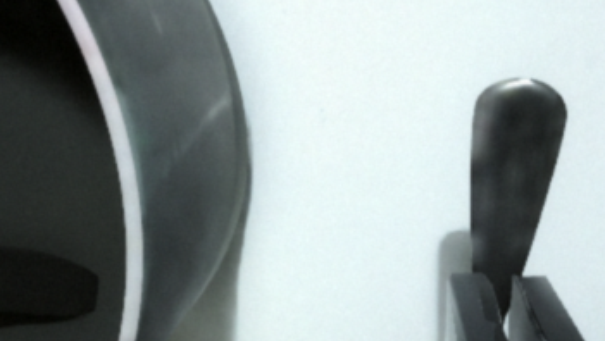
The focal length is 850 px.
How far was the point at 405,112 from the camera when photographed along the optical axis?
231 millimetres

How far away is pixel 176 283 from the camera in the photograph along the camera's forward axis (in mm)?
170

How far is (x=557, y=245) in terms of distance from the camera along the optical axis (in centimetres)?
23.9

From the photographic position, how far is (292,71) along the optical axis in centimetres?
23.0

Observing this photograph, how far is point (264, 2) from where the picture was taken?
0.225m

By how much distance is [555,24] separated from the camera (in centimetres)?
22.2

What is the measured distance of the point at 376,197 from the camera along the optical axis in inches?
9.40

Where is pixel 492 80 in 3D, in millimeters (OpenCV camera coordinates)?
(52, -25, 227)

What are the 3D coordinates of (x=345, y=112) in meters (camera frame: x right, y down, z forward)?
(0.012, -0.016, 0.232)

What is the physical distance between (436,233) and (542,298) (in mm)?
91

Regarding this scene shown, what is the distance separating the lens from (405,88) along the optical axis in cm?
22.9

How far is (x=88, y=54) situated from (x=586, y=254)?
0.163 metres

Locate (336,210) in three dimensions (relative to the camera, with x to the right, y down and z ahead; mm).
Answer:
(10, 12, 241)

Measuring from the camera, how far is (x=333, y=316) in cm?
25.0
